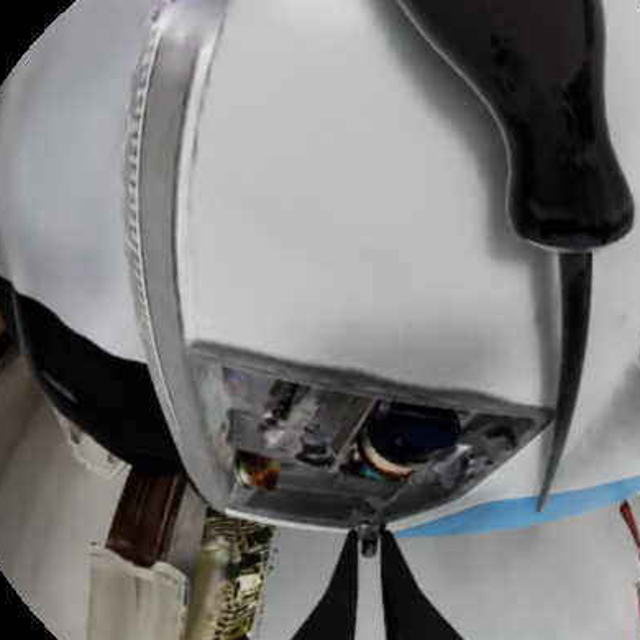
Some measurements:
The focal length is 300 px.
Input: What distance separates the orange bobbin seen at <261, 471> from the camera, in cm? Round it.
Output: 9 cm
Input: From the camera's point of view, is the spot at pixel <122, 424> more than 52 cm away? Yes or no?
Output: no
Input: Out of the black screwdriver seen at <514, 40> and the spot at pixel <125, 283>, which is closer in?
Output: the black screwdriver seen at <514, 40>
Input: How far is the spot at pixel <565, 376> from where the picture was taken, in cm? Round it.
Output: 4 cm
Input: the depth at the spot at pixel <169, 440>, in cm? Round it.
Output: 27 cm
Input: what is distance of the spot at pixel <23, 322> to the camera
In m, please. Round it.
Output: 0.23 m
